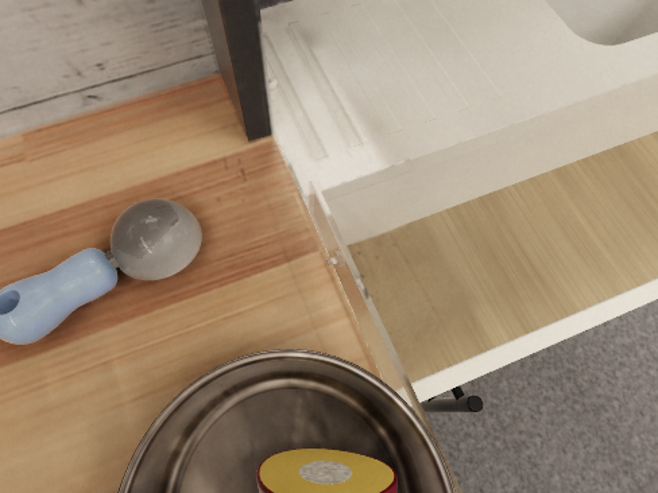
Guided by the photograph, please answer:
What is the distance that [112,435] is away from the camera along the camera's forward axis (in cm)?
14.2

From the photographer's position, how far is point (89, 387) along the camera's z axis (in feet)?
0.48

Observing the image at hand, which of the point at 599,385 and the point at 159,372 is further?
the point at 599,385

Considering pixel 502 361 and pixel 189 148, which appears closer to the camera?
pixel 189 148

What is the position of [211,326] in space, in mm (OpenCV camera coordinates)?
(-48, 32, 159)

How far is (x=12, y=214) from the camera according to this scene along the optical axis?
0.565ft

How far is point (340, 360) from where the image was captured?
12.8 centimetres

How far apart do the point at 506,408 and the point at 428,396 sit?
55.4cm

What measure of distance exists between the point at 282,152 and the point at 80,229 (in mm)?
97

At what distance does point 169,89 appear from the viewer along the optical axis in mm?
203

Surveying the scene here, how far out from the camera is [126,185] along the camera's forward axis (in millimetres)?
181

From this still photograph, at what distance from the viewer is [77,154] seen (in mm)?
186

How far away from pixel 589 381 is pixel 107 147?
2.804 feet

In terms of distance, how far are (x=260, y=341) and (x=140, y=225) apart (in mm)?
64

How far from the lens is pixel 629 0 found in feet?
1.06

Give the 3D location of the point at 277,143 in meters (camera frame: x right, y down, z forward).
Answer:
(-0.025, -0.050, 0.194)

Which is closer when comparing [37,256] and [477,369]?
[37,256]

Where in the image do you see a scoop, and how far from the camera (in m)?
(153, 224), 0.151 m
